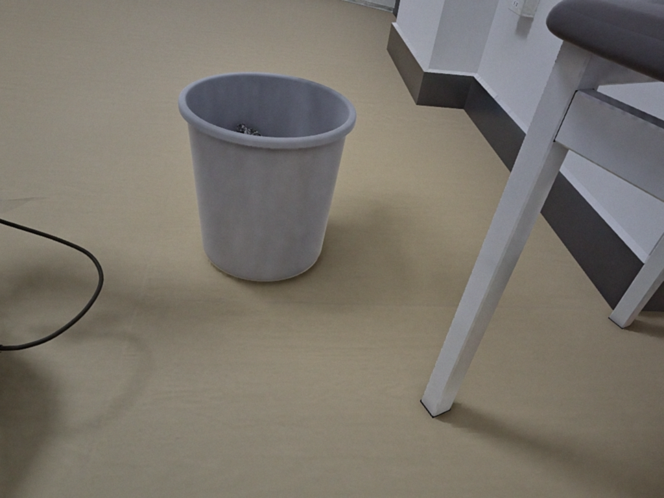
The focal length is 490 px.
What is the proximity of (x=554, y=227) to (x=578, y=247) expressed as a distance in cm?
8.5

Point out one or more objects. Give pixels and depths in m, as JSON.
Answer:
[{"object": "grey trash bin", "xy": [264, 189], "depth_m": 0.594}]

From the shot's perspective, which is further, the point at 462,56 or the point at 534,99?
the point at 462,56

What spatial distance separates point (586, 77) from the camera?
332 millimetres

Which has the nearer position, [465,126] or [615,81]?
[615,81]

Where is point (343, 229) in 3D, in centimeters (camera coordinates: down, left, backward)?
(-3.4, -2.1, -84.0)

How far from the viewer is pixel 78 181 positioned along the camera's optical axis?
855 mm

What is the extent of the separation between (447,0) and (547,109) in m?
1.024

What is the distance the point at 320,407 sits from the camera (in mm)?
552

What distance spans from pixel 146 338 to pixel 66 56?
1.090m

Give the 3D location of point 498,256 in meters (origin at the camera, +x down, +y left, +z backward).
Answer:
(0.007, -0.145, -0.424)

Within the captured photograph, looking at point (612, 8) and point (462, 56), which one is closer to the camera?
point (612, 8)

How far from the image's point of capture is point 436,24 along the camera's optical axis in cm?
127.4

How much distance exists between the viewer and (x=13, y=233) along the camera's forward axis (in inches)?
28.45

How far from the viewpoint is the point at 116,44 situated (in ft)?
4.804

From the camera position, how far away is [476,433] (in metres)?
0.551

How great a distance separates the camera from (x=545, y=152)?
1.193 feet

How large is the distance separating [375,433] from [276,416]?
0.110 m
